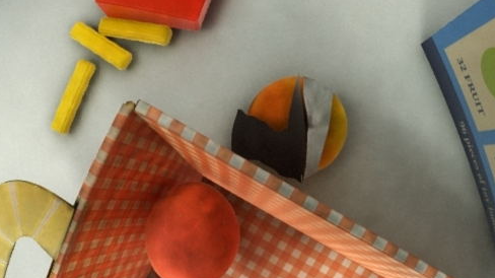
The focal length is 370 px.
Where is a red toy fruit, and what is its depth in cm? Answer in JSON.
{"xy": [206, 219], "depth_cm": 17.5}
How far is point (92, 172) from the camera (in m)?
0.14
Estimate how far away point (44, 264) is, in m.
0.23
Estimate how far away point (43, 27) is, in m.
0.23
